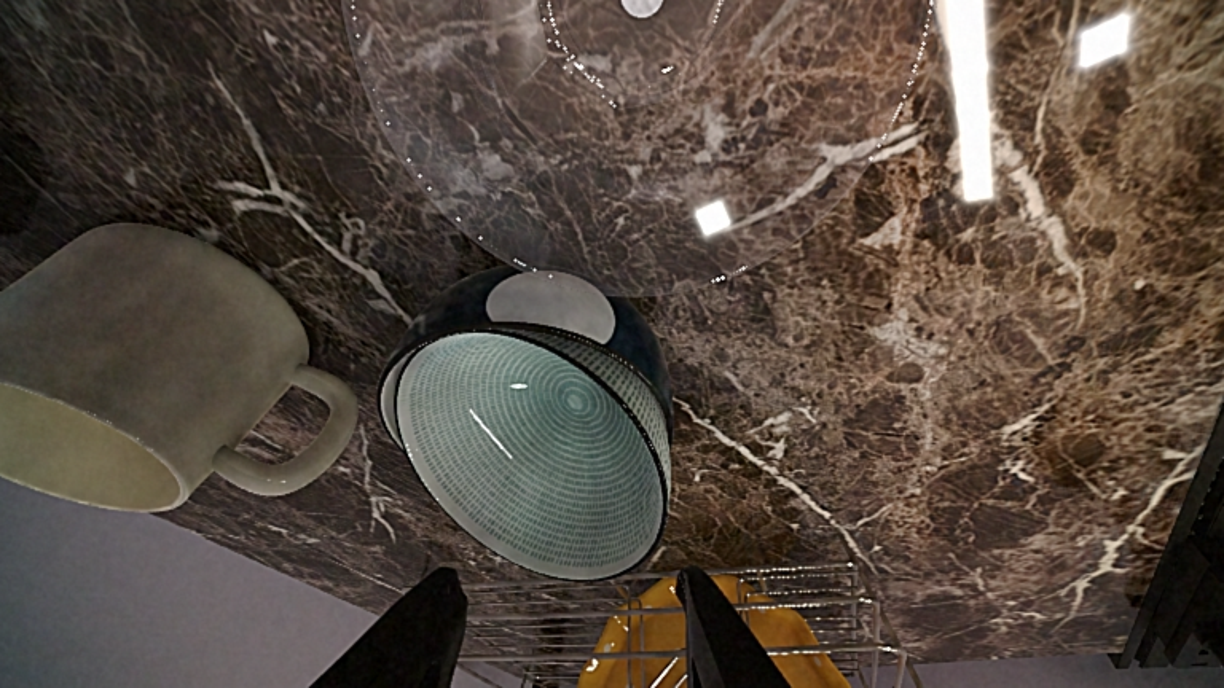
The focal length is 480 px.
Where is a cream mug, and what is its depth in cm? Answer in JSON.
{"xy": [91, 367], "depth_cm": 16.3}
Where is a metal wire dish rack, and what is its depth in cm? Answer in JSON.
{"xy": [906, 660], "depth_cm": 28.5}
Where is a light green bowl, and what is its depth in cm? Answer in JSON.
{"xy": [566, 410], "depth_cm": 22.0}
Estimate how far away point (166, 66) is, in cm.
16.3
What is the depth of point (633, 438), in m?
0.20
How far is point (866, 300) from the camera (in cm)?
20.8
